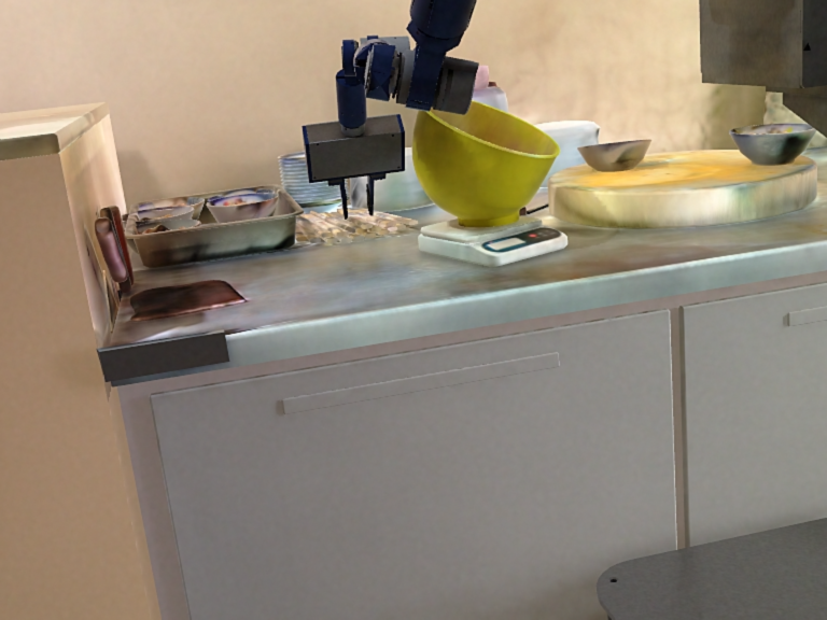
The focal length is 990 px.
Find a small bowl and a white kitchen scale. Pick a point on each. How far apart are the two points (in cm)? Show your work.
Small bowl: pixel (748, 139), depth ≈ 152.8 cm
White kitchen scale: pixel (492, 239), depth ≈ 136.6 cm
Offset in the image plane ≈ 44.2 cm
Depth offset = 152.8 - 136.6 = 16.2 cm
Total distance = √(offset in the image plane² + depth offset²) = √(44.2² + 16.2²) = 47.1 cm
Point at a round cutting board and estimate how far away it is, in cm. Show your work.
Pixel: (718, 197)
Edges: (548, 196), (817, 181)
Apparent size = √((817 - 548)² + (196 - 181)²) = 269 px
Real size ≈ 40.4 cm
Distance = focal length · real size / apparent size = 990 · 40.4 / 269 = 148.7 cm
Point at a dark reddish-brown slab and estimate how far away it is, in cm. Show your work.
Pixel: (150, 300)
Edges: (132, 307), (236, 291)
Apparent size = √((236 - 132)² + (307 - 291)²) = 105 px
Real size ≈ 13.6 cm
Distance = focal length · real size / apparent size = 990 · 13.6 / 105 = 128.2 cm
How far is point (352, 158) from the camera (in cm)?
153.5
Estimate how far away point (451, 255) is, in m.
1.385
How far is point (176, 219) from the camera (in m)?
1.661
